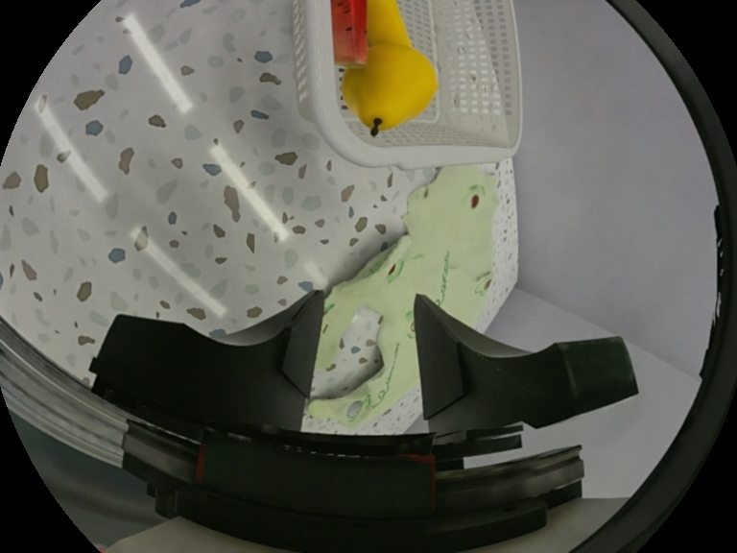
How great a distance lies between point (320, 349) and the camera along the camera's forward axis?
287mm

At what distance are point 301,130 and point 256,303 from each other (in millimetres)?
165

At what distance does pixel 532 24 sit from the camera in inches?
8.67

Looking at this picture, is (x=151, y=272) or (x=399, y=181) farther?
(x=399, y=181)

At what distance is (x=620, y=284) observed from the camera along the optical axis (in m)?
0.433

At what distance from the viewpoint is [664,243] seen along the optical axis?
0.278m

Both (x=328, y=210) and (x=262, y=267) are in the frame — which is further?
(x=328, y=210)

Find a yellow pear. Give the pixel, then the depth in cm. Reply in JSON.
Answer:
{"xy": [389, 104], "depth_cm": 15.3}

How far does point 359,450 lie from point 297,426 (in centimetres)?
5.3

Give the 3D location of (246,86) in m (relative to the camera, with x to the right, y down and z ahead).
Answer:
(-0.097, -0.150, 0.156)

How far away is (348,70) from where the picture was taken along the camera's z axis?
16.5 cm

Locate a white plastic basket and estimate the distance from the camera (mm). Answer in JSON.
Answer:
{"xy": [337, 129], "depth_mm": 115}

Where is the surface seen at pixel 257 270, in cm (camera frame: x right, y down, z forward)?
(-10.1, -0.6, 22.6)

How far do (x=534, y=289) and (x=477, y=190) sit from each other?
1.634 feet

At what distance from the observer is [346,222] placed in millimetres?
271

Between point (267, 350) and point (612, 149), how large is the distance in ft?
1.799

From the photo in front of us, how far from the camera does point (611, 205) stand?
1.146 ft

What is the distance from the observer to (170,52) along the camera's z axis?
0.104 m
